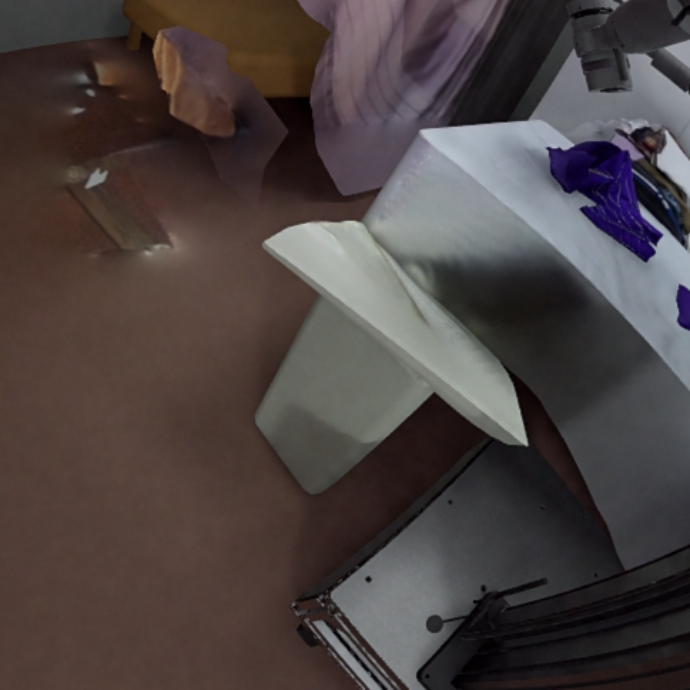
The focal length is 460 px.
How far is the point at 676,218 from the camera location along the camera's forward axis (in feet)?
3.76

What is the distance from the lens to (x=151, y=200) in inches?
56.73

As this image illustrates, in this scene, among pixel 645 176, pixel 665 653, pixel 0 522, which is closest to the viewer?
pixel 665 653

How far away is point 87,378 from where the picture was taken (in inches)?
39.27

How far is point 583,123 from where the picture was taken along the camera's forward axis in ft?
4.70

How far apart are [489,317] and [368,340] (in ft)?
0.69

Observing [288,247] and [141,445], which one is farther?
[141,445]

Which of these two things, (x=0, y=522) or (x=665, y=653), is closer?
(x=665, y=653)

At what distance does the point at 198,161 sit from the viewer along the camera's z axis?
1672mm

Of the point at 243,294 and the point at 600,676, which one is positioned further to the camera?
the point at 243,294

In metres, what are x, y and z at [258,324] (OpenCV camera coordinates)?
(-0.248, -0.059, 1.314)

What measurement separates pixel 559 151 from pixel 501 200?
30.9 centimetres

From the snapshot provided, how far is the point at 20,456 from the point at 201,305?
2.145ft

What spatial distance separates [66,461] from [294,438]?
0.52 m

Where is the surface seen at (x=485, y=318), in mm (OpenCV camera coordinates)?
(237, -42, 755)

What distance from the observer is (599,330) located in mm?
632

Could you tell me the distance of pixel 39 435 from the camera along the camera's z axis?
2.839ft

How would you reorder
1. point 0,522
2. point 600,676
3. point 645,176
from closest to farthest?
point 600,676, point 0,522, point 645,176

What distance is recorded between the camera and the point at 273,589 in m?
0.90

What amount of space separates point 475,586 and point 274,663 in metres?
0.48

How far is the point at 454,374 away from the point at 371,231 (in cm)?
30.4

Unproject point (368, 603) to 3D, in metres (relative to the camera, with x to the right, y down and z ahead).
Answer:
(0.038, 0.352, 0.562)

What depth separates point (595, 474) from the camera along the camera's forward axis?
0.74 metres
